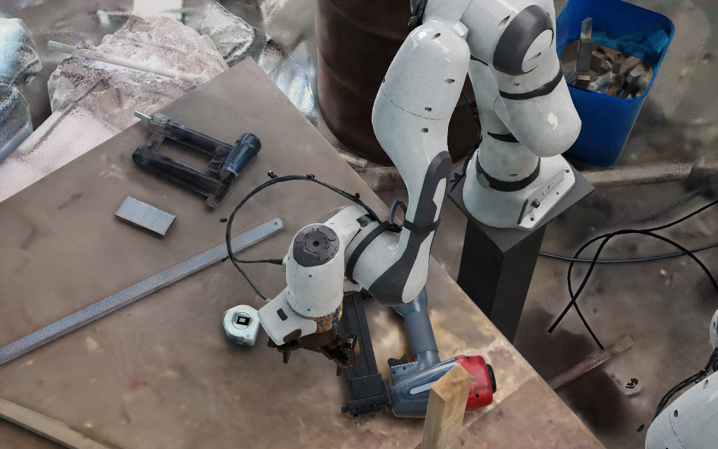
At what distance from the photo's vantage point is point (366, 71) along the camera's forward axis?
10.021 feet

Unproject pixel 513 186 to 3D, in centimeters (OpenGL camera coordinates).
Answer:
(28.0, 6.9, -211.4)

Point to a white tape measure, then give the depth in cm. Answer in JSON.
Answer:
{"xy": [235, 326], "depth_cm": 208.4}

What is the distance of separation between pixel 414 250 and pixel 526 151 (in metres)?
0.434

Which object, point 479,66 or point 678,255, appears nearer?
point 479,66

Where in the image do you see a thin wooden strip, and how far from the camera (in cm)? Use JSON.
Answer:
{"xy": [48, 431], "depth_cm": 198.6}

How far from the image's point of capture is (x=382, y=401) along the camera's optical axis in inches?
78.81

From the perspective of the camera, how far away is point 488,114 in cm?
200.6

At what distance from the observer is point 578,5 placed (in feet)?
10.848

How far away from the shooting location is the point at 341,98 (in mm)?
3249

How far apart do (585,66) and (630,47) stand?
0.152 m

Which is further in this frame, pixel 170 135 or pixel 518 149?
pixel 170 135

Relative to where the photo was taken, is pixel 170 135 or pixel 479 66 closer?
pixel 479 66

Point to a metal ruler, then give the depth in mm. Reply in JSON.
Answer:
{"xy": [204, 257], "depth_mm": 2184}

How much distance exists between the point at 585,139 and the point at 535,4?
1703 millimetres

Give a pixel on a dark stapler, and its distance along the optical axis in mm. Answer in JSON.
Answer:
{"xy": [217, 191], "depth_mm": 2232}

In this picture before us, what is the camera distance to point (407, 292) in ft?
5.649

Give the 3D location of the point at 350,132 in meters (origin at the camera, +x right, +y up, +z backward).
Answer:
(-0.023, 0.265, -3.346)

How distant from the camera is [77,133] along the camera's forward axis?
315.0 cm

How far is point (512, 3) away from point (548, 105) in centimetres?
30.0

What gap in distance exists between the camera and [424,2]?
1638 mm
